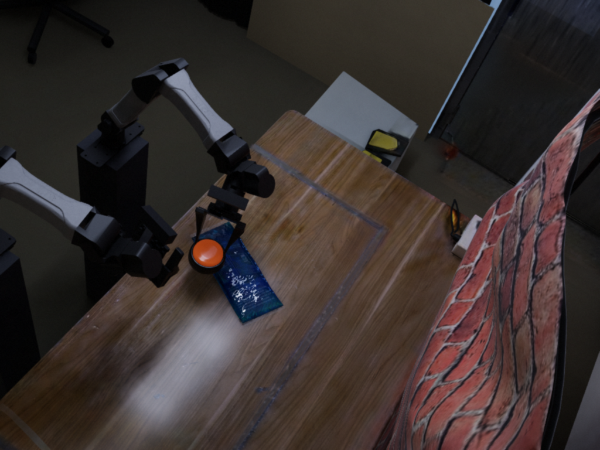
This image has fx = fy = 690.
the orange button seen at <203, 262> distance from viewpoint (meters) = 1.65
point <140, 220> vs the white power outlet box seen at <463, 243> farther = white power outlet box seen at <463, 243>
point <269, 253> observed depth (meters) = 1.86
depth at point <71, 165> (meters) = 2.94
measured distance the white power outlet box seen at <463, 243> to the orange button seen at <203, 262> (meters) = 0.76
excess range of point <85, 293> relative to point <139, 430> (meters) = 1.10
point <472, 14> distance from viewpoint (meters) = 2.90
